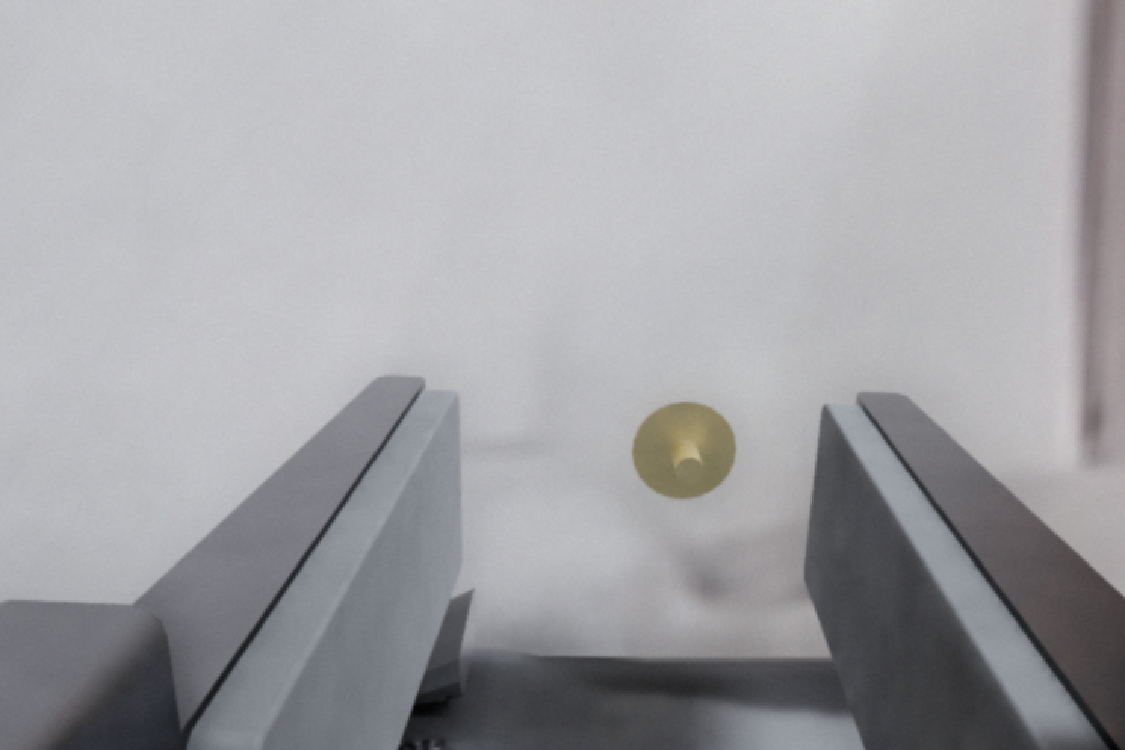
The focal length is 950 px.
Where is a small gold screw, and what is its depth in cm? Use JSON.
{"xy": [669, 460], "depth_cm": 10.9}
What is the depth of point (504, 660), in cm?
10.6
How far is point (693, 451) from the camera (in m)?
0.10
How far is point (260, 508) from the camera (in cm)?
5.8
